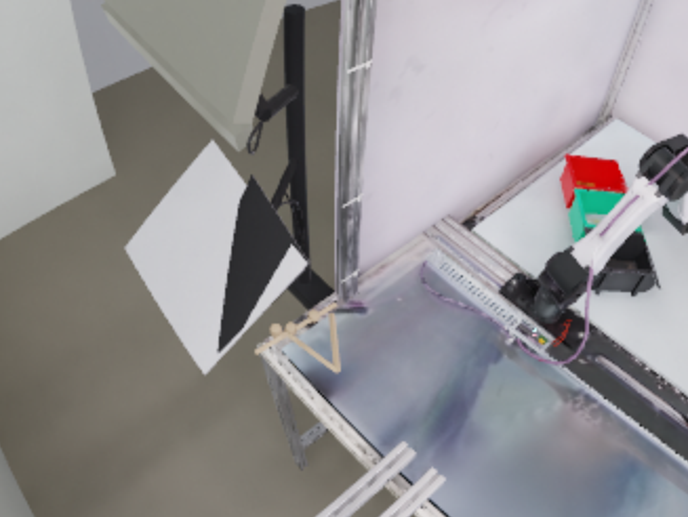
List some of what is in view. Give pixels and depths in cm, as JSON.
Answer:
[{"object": "red bin", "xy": [613, 179], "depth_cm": 127.3}]

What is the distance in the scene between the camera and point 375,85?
2.520 feet

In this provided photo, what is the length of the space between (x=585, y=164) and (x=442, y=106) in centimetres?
53.6

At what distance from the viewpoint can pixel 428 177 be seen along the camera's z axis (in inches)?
41.27

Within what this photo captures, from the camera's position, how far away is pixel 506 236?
118.5cm

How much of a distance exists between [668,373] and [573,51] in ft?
2.451

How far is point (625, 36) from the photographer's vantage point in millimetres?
1290

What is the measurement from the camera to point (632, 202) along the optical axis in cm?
86.2

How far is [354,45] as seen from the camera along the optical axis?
654mm

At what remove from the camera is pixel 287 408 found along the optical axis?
126.3 cm

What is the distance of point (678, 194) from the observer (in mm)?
828

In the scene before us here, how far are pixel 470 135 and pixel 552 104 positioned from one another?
33.2 cm

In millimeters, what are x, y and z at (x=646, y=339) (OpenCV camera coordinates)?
(608, 180, 1007)

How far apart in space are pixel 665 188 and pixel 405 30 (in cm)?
51.3

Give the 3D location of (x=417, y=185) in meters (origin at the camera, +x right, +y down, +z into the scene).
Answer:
(0.139, -0.138, 1.042)
